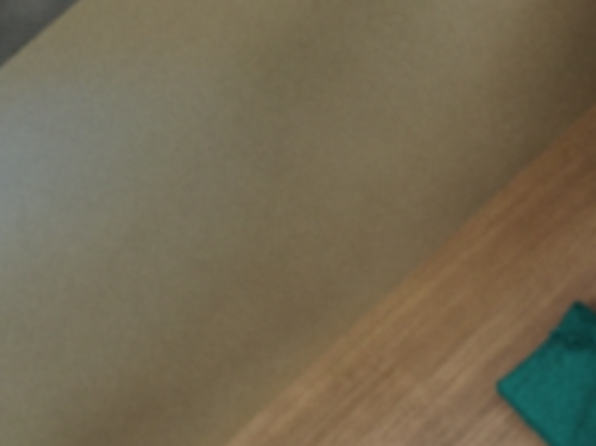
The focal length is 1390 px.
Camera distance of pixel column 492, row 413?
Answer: 1.79 m
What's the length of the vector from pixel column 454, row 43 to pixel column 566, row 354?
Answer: 0.42 m
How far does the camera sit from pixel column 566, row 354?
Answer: 1.73 m
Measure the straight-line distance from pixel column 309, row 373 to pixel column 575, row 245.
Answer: 0.40 m
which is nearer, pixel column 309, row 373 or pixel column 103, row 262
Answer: Pixel column 103, row 262
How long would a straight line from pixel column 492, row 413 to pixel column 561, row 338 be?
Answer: 0.13 m
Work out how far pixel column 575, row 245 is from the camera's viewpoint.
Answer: 1.85 m
